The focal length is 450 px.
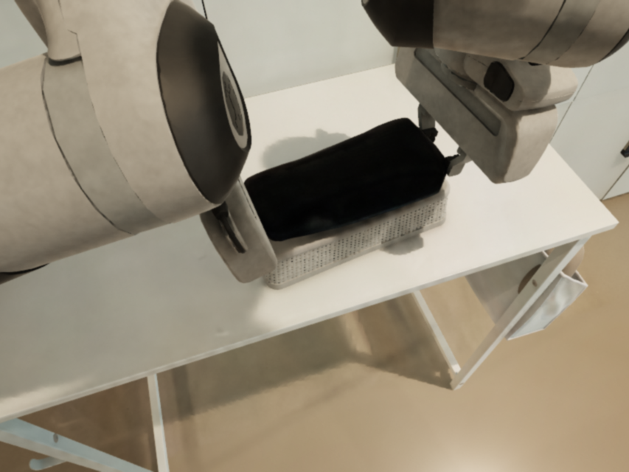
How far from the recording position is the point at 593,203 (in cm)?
57.9

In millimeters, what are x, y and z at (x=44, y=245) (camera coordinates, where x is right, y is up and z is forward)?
(-126, -4, 209)

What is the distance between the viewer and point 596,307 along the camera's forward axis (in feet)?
4.303

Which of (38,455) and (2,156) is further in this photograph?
(38,455)

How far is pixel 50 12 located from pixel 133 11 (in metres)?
0.034

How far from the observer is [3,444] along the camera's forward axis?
114.6cm

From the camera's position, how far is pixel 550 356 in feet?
4.046

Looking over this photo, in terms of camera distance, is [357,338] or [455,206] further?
[357,338]

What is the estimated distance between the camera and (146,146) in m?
0.186

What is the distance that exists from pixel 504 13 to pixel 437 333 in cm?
105.2

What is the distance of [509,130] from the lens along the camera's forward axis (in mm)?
379

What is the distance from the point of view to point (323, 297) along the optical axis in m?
0.515

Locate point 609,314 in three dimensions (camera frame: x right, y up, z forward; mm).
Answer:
(855, -228, 1297)

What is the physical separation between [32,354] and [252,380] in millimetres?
791

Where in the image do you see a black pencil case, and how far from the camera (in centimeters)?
(325, 193), 45.2 centimeters

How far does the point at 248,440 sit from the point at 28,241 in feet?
3.495

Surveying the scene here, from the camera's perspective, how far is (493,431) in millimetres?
1130
